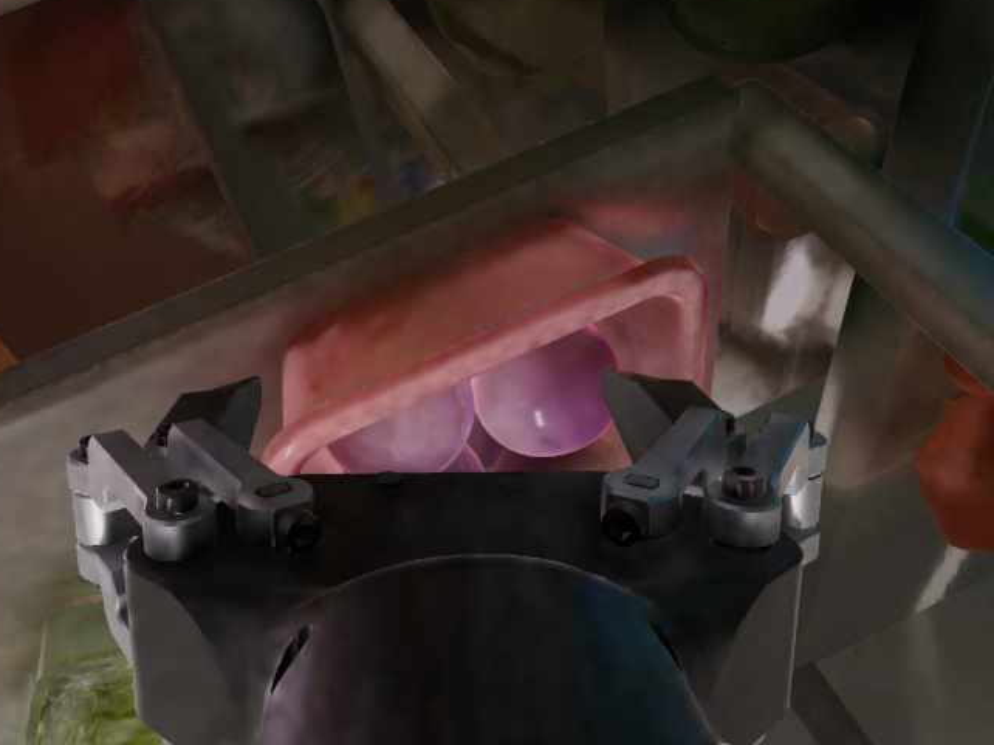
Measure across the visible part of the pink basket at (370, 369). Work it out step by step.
Physical size ~ 18.4 cm
Edges: (281, 383), (709, 284)
Size in pixels = sqrt((709 - 281)**2 + (383 - 284)**2) = 439 px
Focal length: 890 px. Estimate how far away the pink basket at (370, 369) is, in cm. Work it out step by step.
Depth = focal length * physical size / size in pixels = 890 * 18.4 / 439 = 37.3 cm
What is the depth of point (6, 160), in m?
0.694
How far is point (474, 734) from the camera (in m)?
0.068
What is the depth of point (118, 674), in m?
0.470
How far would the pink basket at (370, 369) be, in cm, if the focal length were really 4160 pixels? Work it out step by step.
Depth = focal length * physical size / size in pixels = 4160 * 18.4 / 439 = 174.4 cm
